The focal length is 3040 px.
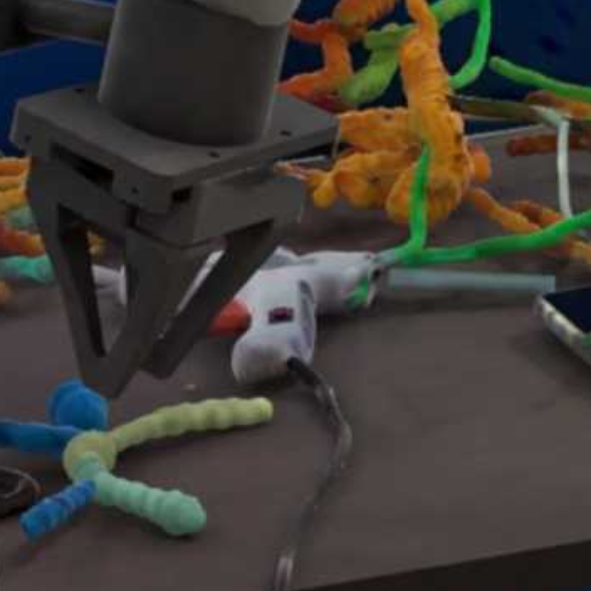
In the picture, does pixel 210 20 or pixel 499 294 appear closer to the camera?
pixel 210 20

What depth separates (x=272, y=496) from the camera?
1.07 meters

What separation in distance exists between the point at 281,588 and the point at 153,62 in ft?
0.57

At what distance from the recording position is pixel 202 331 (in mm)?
1040

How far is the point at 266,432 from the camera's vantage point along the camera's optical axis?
1135mm

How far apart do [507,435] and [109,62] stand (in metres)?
0.22

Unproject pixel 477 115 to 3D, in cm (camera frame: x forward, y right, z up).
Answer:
(133.2, 8.0, 7.9)

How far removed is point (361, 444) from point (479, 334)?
120 mm

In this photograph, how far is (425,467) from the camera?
1083 millimetres

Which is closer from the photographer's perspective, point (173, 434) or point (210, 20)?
point (210, 20)

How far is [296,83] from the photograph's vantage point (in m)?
1.40

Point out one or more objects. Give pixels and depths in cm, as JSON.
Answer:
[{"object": "black glue gun cord", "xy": [284, 576], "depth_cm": 98.0}, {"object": "scissors", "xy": [12, 481], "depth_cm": 109.9}, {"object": "green pipe cleaners", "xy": [410, 254], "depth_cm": 126.2}]

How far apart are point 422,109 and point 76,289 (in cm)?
33.4

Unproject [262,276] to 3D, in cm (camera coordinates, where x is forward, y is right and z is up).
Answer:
(124.8, -1.3, 0.8)

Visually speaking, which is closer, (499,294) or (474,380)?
(474,380)

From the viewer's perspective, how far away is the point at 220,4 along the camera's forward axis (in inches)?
37.83

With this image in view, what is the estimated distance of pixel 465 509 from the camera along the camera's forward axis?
1041 mm

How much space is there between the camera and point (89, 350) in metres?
1.02
